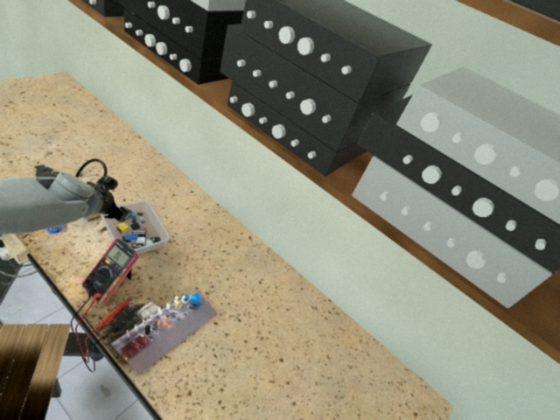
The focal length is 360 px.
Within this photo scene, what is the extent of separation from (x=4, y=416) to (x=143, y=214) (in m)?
0.695

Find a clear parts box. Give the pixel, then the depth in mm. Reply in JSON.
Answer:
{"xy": [157, 232], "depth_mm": 1247}

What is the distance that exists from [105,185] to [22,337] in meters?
0.690

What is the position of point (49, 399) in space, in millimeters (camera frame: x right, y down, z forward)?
(-699, 574, 1092)

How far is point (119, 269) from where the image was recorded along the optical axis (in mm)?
1014

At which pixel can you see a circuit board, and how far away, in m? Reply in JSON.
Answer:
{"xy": [135, 350], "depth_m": 0.945}

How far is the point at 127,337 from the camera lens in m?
0.964

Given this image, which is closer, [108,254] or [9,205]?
[9,205]

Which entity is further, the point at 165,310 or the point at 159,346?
the point at 165,310

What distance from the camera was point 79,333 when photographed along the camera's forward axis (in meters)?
1.521

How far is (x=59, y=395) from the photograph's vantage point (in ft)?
4.777

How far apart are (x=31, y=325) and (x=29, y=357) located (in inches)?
4.42

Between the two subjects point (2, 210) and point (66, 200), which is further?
point (66, 200)

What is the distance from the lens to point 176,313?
41.31 inches

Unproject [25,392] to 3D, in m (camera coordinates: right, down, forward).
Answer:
(-0.767, 0.551, 1.088)

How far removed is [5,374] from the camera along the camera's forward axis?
110.7 cm

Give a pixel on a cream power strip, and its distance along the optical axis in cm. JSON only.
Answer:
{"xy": [17, 252], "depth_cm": 106.9}

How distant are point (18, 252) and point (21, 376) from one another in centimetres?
39.2

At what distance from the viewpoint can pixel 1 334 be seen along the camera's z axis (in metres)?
1.181

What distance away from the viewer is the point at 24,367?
1133 mm
